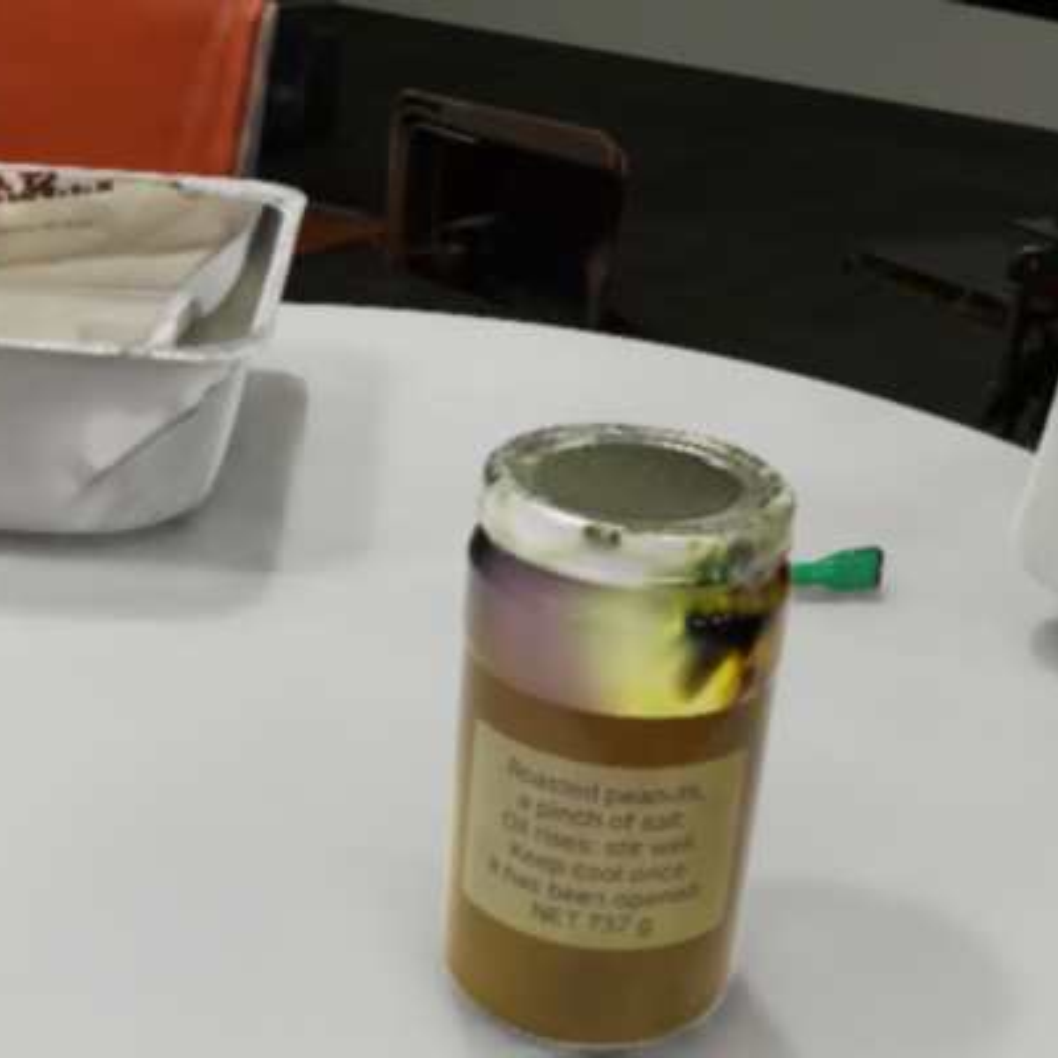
1. How far away does the brown jar located at 593,913 sit from the point where this was shot (mm)? Answer in JSON.
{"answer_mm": 470}
2. Width across the brown jar located at 593,913, please. (in mm) Answer in JSON.
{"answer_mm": 85}
3. How far away from the viewer does the silver foil tray located at 144,440 sit (mm)? Answer in JSON.
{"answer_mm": 753}
